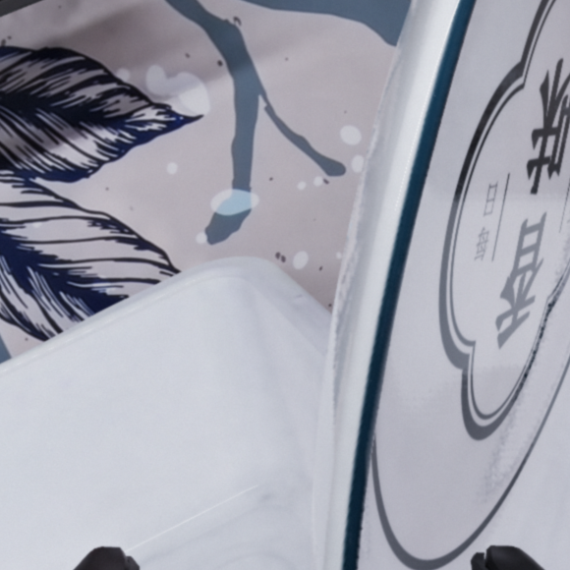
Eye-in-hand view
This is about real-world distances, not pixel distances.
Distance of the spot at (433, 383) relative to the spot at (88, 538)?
48.2 cm
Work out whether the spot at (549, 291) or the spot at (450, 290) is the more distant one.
the spot at (549, 291)
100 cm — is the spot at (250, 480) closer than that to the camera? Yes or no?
yes
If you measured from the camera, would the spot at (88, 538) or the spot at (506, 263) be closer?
the spot at (506, 263)
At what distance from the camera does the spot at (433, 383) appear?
13.8 cm
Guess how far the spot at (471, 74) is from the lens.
12.2 cm
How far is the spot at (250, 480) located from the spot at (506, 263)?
46.9 cm
